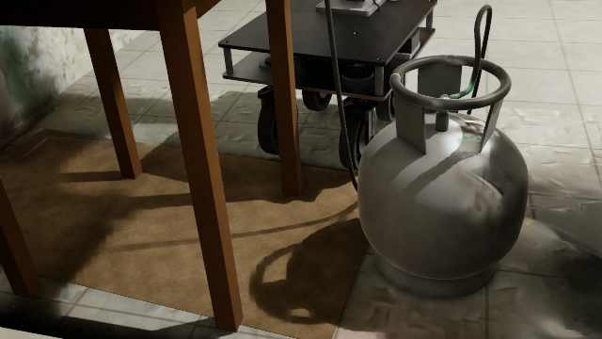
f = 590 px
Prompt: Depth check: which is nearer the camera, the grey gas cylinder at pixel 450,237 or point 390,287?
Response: grey gas cylinder at pixel 450,237

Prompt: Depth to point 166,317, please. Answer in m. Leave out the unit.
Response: 1.27

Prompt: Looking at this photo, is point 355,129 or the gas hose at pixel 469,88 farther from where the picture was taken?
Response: point 355,129

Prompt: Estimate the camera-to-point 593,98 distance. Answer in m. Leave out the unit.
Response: 2.01

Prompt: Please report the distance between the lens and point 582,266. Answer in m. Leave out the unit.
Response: 1.33

